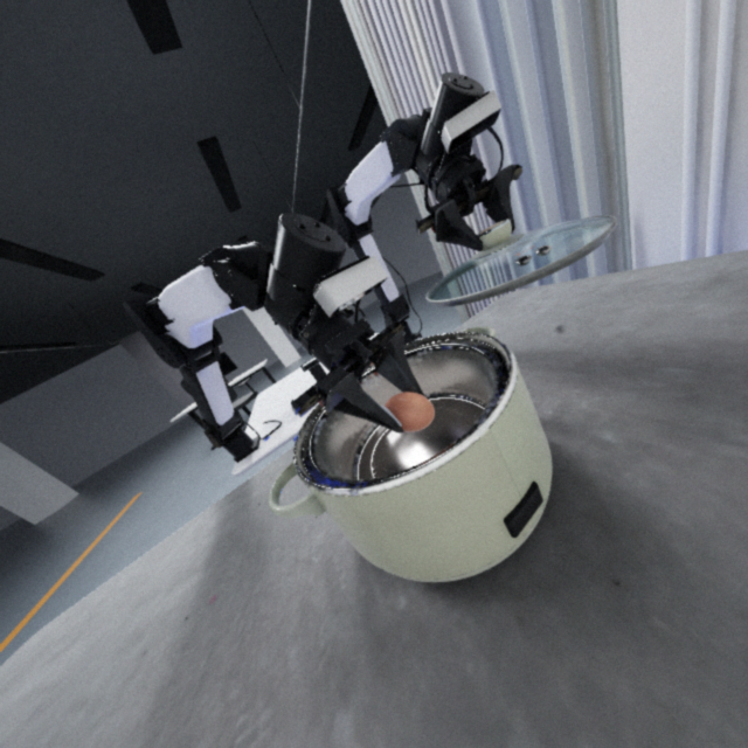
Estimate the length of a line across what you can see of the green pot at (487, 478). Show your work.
Actual size ≈ 23.4 cm
Edge pixels: (373, 564), (494, 329)
Size in the image = √((494 − 373)² + (564 − 329)²) = 264 px
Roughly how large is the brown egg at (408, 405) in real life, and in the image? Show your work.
Actual size ≈ 4.3 cm
Edge pixels: (399, 393), (426, 427)
Size in the image = √((426 − 399)² + (427 − 393)²) = 43 px
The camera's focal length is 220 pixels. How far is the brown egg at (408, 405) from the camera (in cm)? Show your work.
Depth = focal length × actual size / size in the image = 220 × 4.3 / 43 = 22.0 cm
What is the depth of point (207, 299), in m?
0.280
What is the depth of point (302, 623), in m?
0.213
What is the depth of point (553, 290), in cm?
55.5
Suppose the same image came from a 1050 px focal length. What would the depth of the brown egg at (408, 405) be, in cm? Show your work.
Depth = focal length × actual size / size in the image = 1050 × 4.3 / 43 = 105.0 cm
